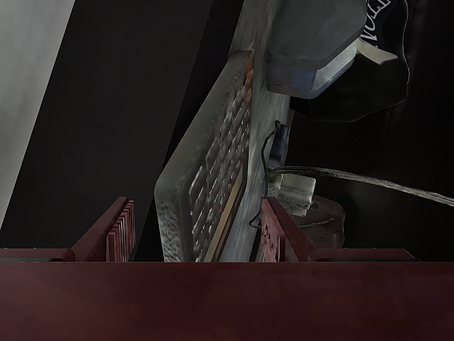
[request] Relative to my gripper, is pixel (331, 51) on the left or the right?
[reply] Right.
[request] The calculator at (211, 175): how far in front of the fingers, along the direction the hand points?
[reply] Roughly 24 mm.
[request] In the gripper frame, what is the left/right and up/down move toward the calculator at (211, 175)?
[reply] 7 mm right and 15 mm up should do it.
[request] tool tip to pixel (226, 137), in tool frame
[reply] To get to pixel (226, 137): 15 mm right, 32 mm up and 41 mm forward.
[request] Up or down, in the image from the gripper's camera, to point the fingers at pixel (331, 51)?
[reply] Needs to go up.
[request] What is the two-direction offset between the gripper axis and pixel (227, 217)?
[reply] The in-plane displacement from the gripper axis to pixel (227, 217) amounts to 20 mm right and 34 mm down.
